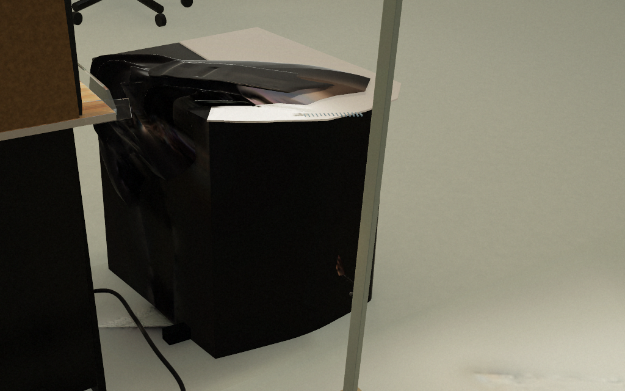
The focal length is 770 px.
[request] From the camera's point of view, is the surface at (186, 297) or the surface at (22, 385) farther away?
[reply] Farther: the surface at (186, 297)
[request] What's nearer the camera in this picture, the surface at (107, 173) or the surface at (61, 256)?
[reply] The surface at (61, 256) is nearer the lens.
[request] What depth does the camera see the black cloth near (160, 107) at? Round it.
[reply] Somewhere near 4 ft.
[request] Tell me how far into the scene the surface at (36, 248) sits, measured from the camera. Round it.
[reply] Depth: 4 ft.
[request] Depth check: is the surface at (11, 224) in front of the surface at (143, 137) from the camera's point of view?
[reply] yes
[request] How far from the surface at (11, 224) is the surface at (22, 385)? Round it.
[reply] Close to 1 ft.
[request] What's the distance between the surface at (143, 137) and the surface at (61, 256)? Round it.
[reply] approx 1 ft
